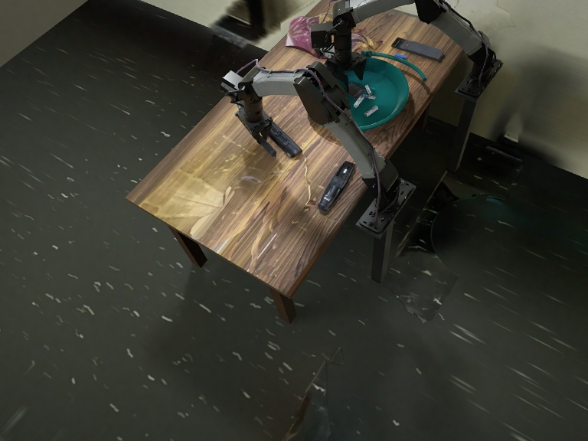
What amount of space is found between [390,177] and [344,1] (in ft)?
1.869

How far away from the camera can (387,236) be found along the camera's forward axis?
146.6cm

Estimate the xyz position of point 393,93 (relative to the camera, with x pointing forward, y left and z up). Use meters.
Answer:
(1.588, -0.345, 0.440)

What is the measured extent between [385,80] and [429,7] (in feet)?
1.103

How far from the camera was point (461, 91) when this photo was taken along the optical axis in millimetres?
1545

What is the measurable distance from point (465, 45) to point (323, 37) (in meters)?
0.447

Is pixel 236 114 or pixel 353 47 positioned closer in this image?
pixel 236 114

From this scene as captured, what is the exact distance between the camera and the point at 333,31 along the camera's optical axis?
1.416 meters

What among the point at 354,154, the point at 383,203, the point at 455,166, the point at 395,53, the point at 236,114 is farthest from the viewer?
the point at 455,166

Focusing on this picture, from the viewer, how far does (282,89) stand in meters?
1.184

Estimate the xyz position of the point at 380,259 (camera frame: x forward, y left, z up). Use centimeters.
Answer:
(160.7, -30.1, -13.8)

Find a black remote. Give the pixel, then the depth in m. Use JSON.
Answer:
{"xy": [285, 142], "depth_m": 1.520}

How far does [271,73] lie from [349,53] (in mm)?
401

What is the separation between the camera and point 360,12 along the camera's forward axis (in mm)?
1355

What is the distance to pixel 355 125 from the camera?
45.89 inches

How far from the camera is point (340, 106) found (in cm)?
115.7

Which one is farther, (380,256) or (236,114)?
(380,256)

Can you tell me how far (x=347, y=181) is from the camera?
4.658ft
